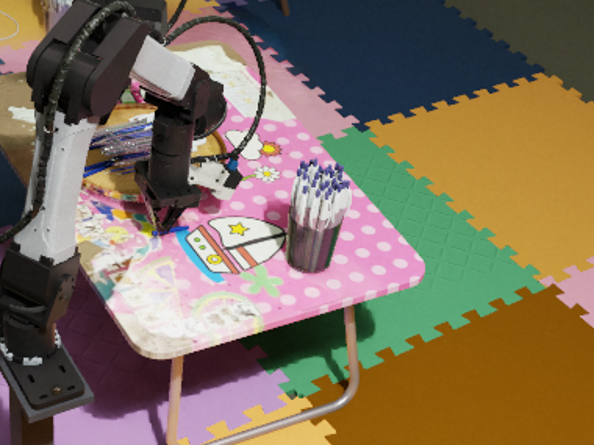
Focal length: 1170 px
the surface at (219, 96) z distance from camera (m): 1.7
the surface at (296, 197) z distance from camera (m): 1.7
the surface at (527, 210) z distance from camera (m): 2.4
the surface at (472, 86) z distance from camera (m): 2.8
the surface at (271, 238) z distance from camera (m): 1.8
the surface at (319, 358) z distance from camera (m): 2.0
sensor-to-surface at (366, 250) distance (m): 1.8
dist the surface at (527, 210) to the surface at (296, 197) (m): 0.9
